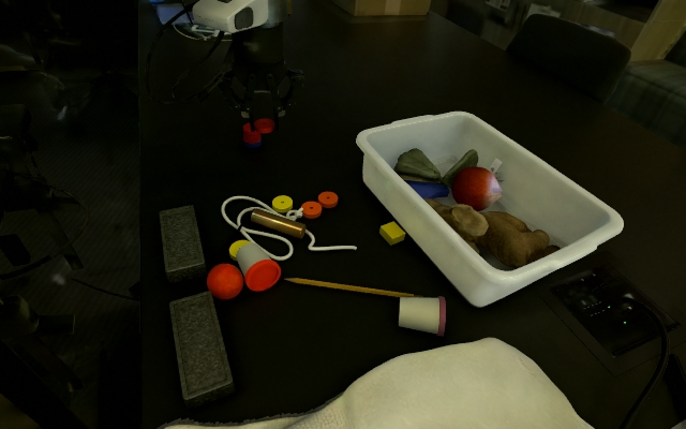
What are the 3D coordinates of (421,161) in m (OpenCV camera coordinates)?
(0.146, -0.098, 0.700)

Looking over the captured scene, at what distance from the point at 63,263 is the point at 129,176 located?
545 millimetres

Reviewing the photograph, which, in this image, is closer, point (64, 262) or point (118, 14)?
point (64, 262)

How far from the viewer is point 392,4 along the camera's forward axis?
1.60 meters

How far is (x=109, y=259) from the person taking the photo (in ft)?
4.70

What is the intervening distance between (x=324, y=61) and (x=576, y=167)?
29.73 inches

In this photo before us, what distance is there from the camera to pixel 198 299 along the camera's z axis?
0.46m

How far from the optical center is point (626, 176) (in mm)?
822

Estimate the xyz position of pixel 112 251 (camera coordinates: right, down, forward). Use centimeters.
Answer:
(-89.4, 14.3, 146.1)

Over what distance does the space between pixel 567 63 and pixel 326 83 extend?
78.4 cm

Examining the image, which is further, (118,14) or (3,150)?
(118,14)

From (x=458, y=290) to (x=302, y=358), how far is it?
23.7cm

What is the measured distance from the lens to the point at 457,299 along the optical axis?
0.53 m

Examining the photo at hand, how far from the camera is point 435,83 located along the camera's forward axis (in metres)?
1.11

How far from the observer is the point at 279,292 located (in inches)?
20.29

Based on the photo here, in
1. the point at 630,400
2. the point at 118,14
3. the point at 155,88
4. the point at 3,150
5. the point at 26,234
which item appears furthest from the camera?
the point at 118,14

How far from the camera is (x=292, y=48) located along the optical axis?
1219 mm
